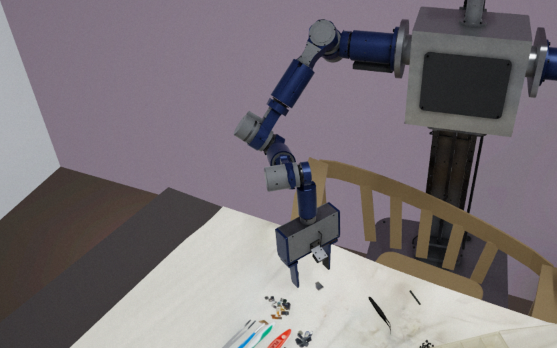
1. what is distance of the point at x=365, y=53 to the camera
Roughly 1.39 meters
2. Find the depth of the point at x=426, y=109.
Roughly 1.37 meters
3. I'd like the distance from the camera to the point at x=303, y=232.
Roughly 1.22 meters
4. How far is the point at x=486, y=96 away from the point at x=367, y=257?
Roughly 0.90 meters
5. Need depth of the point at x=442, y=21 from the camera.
Roughly 1.30 meters
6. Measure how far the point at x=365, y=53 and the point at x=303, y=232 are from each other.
Roughly 0.51 meters
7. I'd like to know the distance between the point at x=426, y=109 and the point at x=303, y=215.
Roughly 0.45 meters
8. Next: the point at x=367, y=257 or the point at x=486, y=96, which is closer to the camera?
The point at x=486, y=96
